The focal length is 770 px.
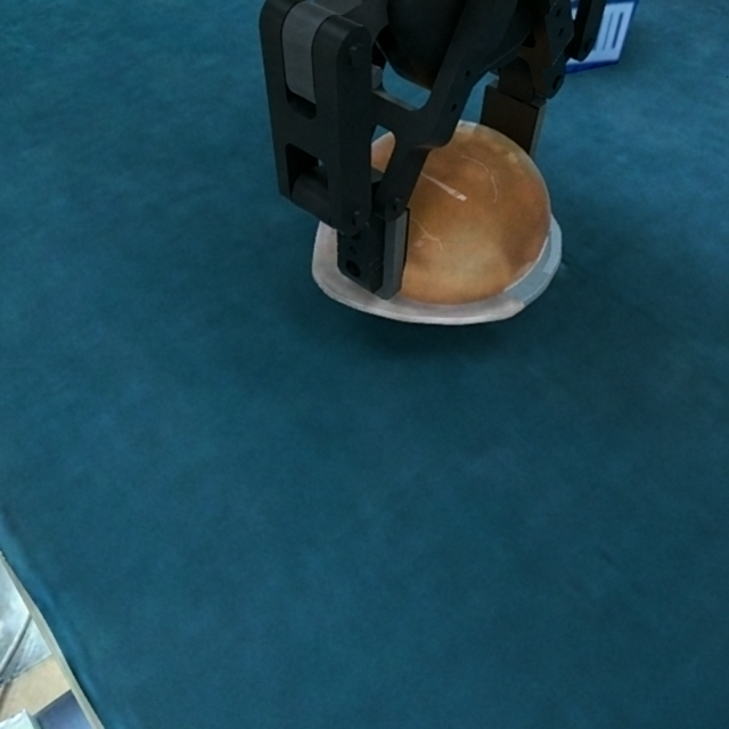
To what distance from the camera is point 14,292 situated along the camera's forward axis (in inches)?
11.88

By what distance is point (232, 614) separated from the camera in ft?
0.731

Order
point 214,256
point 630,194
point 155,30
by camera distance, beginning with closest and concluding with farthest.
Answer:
point 214,256, point 630,194, point 155,30

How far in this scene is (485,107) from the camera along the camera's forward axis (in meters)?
0.279

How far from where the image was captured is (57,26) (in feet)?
1.407

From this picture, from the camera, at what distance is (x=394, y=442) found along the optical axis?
260 millimetres

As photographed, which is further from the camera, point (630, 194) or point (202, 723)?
point (630, 194)

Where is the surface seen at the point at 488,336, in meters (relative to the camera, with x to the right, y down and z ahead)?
(0.047, -0.011, 0.290)

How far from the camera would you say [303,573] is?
23.1cm

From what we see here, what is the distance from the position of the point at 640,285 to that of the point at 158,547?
0.685 feet

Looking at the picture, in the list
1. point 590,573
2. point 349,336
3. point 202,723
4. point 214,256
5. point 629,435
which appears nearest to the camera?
point 202,723

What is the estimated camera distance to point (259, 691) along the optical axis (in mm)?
210

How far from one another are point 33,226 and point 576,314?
0.229m

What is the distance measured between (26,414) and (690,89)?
1.160ft

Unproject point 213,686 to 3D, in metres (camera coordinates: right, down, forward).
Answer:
(-0.041, 0.088, 0.210)

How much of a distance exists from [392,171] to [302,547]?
0.116 m

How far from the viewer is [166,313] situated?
296 mm

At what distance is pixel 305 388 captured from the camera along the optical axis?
27.4 centimetres

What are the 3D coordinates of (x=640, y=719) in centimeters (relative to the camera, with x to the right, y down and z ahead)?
(7.5, 9.6, 20.6)

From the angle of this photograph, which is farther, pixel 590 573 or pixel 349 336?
pixel 349 336

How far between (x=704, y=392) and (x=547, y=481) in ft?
0.237

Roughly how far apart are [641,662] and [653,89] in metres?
0.299

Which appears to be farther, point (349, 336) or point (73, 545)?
point (349, 336)
